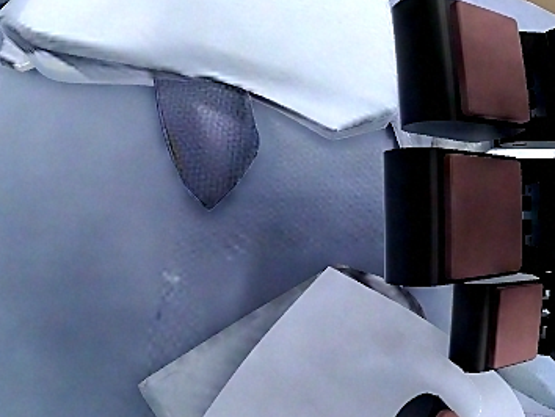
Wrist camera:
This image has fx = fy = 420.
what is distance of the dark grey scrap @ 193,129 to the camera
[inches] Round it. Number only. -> 6
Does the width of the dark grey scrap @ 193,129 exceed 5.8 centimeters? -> No
